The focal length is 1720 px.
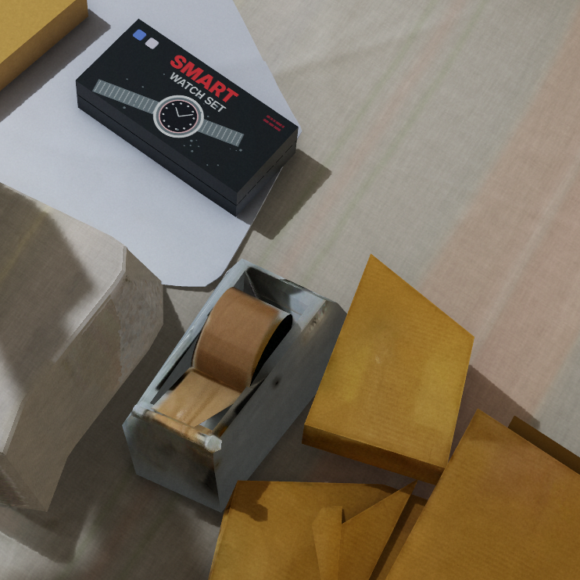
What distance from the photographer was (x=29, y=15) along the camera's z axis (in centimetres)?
162.3

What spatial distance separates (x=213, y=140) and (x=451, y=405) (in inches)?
13.31

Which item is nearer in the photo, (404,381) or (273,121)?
(404,381)

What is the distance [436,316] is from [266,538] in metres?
0.238

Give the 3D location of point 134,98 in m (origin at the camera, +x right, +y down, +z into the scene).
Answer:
(-0.143, -0.176, 1.580)

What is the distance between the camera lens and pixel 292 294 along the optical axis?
4.817 ft

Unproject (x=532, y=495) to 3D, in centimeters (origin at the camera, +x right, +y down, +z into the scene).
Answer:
(19.7, 16.7, 138.8)

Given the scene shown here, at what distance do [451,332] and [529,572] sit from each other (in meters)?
0.218

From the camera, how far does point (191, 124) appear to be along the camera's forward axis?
1.570 m

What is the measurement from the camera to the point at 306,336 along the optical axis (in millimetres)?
1457

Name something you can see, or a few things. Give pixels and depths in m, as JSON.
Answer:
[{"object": "gray tape dispenser", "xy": [240, 368], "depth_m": 1.412}, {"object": "brown cardboard box", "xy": [399, 374], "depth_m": 1.435}, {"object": "black smartwatch box", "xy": [141, 87], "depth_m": 1.586}]

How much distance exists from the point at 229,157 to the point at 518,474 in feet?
1.299

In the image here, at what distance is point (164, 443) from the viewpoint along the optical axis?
4.618 feet

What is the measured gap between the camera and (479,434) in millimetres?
1411

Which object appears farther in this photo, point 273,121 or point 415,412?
point 273,121

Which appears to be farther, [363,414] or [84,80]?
[84,80]

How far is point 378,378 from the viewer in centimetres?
143.3

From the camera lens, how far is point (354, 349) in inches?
56.89
